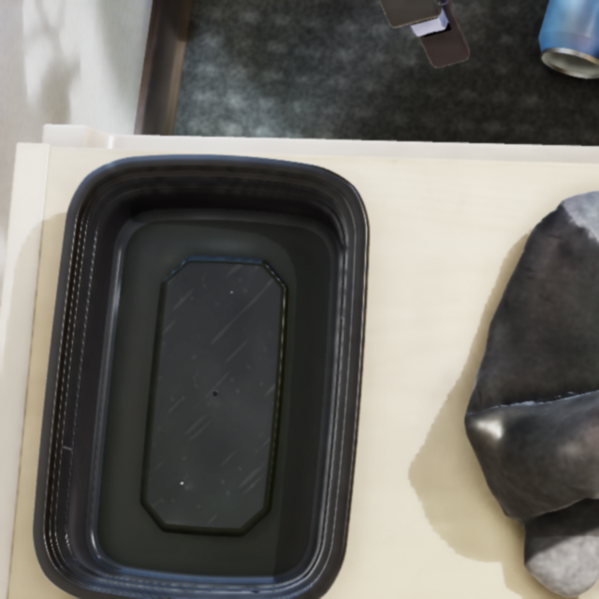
* **the point at (328, 389) camera range:** 116.0 centimetres.
* **shallower of the black container located at (203, 475) and the point at (509, 136):** The black container located at (203, 475).
* **the point at (551, 168) range from camera:** 117.5 centimetres.
* **the point at (226, 412) z distance from camera:** 116.2 centimetres.
* **measured depth of the point at (146, 497):** 115.6 centimetres.
